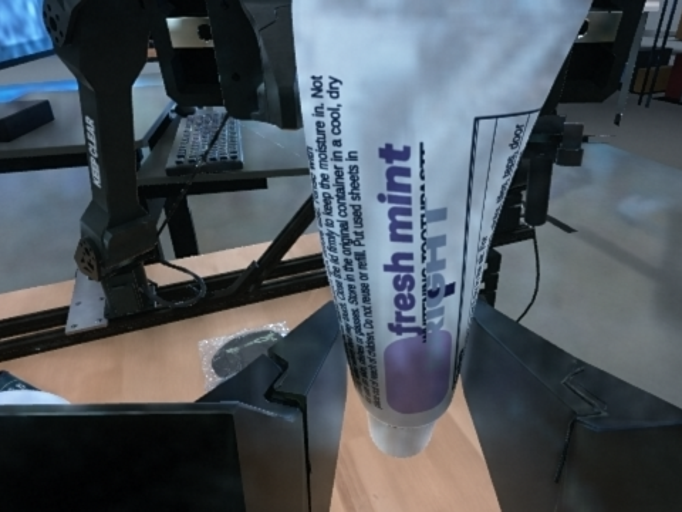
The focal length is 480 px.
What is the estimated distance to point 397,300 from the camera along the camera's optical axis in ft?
0.254

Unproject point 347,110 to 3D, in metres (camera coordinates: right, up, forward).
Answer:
(0.001, 0.019, 0.062)

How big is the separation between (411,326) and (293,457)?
0.105ft

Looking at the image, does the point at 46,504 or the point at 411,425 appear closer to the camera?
the point at 46,504

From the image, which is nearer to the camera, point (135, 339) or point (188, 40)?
point (188, 40)

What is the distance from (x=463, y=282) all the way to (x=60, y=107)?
145.4cm

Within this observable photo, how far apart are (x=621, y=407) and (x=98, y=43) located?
19.54 inches

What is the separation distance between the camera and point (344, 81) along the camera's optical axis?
2.40 inches

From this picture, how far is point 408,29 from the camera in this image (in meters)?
0.057

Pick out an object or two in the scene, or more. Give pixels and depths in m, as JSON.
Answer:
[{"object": "white toothpaste tube", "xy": [426, 87], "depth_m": 0.060}]

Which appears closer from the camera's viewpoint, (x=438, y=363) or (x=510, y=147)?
(x=510, y=147)

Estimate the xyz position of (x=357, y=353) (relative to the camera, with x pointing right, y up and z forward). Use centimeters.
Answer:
(0.3, -1.8, 8.7)

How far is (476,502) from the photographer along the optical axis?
427mm

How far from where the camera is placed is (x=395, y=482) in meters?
0.448

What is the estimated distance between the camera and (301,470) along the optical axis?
61 mm

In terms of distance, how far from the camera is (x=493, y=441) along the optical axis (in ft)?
0.279

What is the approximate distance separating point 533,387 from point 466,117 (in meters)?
0.040

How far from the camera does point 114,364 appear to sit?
605 millimetres
